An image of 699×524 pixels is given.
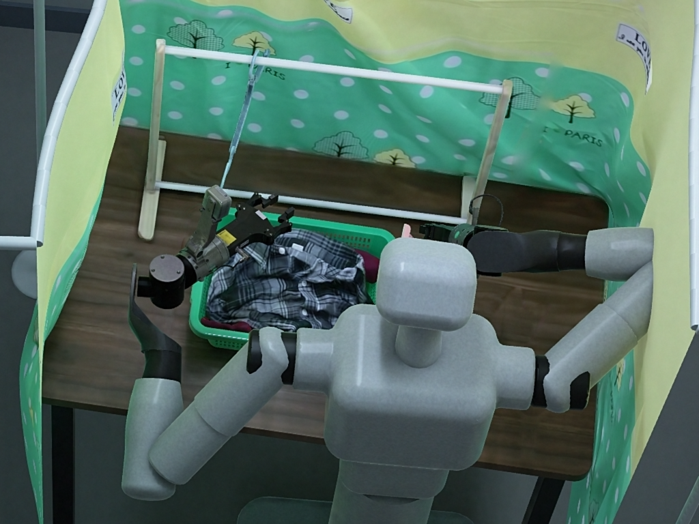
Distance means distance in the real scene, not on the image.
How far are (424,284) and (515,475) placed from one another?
156.0 centimetres

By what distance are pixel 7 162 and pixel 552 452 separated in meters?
1.66

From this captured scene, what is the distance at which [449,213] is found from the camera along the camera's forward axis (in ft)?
15.27

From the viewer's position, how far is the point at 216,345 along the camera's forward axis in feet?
14.56

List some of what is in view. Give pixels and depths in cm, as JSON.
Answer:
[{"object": "clothing rack", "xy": [471, 189], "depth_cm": 466.7}, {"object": "blue folding hanger", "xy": [239, 128], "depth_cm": 429.4}]

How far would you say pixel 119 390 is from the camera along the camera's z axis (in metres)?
4.39

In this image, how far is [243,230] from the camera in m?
4.17

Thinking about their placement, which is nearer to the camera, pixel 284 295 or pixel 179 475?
pixel 179 475

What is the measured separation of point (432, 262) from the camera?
3.74 m

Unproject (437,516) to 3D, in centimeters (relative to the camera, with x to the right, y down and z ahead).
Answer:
(17.2, 49.8, 484.9)

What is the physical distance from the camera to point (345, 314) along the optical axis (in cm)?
392.1

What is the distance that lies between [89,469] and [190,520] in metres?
0.24

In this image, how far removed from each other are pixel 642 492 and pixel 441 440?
4.619 feet

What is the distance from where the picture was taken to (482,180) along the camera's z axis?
14.677 feet

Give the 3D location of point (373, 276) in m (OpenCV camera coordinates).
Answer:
(0.043, 0.027, 4.492)

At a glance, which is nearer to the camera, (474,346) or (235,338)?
(474,346)

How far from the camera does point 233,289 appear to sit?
4.43 metres

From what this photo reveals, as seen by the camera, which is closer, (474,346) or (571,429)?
(474,346)
